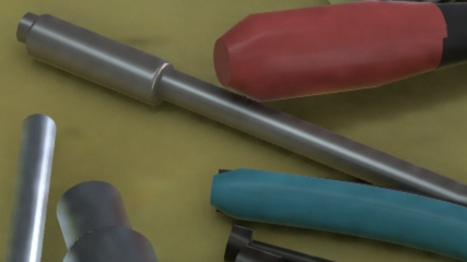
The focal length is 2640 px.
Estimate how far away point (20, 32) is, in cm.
68.3
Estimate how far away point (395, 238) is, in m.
0.625
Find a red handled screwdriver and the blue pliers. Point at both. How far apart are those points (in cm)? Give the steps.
Red handled screwdriver: pixel (386, 33), depth ~ 65.4 cm
Blue pliers: pixel (376, 206), depth ~ 62.3 cm
Gap in the image plane ~ 4.4 cm
Depth gap = 65.4 - 62.3 = 3.1 cm
Distance = sqrt(gap in the image plane**2 + depth gap**2) = sqrt(4.4**2 + 3.1**2) = 5.4 cm
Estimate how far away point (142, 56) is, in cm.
66.7
